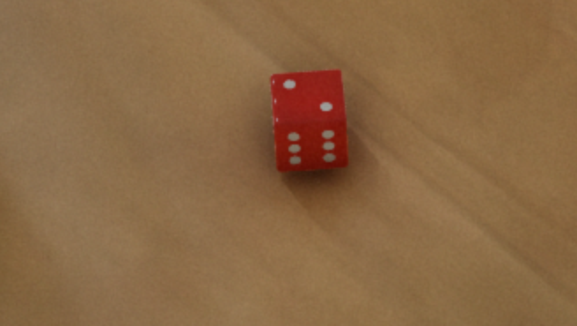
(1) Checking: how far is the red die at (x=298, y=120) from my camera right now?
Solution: I'd estimate 0.729 m.
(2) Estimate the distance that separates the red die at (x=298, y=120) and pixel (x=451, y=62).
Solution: Looks like 0.047 m.
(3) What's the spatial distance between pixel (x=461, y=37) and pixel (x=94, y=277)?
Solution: About 0.102 m.
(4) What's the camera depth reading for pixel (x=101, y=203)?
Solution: 0.737 m, roughly.
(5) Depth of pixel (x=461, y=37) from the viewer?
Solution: It's about 0.765 m away.
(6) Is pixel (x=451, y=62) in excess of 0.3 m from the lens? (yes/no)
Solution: Yes.
